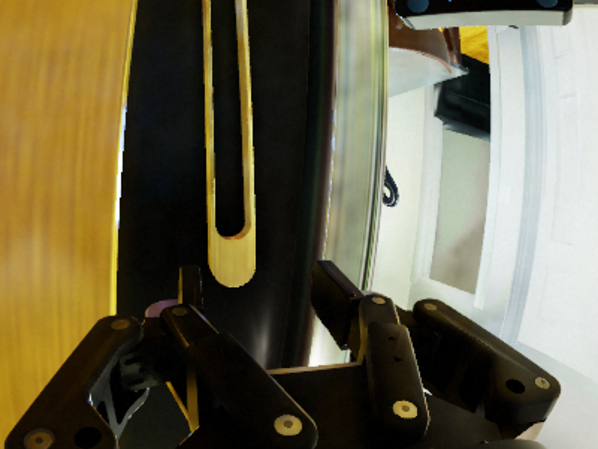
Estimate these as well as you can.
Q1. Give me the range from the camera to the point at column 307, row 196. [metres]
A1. 0.256 m.

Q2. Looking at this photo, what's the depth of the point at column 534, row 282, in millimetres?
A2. 1630 mm.

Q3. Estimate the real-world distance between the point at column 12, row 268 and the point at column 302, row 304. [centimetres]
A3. 17.9 cm.

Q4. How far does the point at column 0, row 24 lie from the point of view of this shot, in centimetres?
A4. 16.6 cm.

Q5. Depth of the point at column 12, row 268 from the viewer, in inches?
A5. 7.0 in.

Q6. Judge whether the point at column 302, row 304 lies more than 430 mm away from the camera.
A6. No.

